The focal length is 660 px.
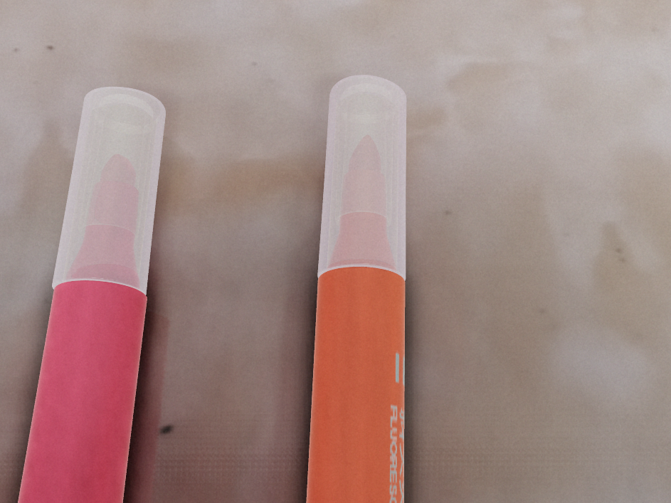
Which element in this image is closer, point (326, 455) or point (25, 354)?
point (326, 455)

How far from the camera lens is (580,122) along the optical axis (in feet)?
0.439

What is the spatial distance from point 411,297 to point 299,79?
0.170 ft

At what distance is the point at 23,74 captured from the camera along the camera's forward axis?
0.139m

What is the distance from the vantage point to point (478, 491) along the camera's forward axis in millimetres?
110

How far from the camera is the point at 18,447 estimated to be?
0.370 feet

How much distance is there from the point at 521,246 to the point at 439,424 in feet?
0.121

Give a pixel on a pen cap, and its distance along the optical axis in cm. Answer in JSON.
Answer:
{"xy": [119, 168], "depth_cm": 11.4}

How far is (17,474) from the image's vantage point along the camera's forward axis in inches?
4.38

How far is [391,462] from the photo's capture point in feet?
0.321

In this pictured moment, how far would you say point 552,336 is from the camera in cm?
11.8

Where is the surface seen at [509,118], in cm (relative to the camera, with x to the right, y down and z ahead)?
(3.5, -2.7, 13.4)

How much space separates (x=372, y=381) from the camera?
3.96 inches

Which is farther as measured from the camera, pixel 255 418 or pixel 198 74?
pixel 198 74

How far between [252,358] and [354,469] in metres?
0.031

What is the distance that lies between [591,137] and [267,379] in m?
0.080

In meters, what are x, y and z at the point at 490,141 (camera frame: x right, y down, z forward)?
(0.031, -0.022, 0.132)
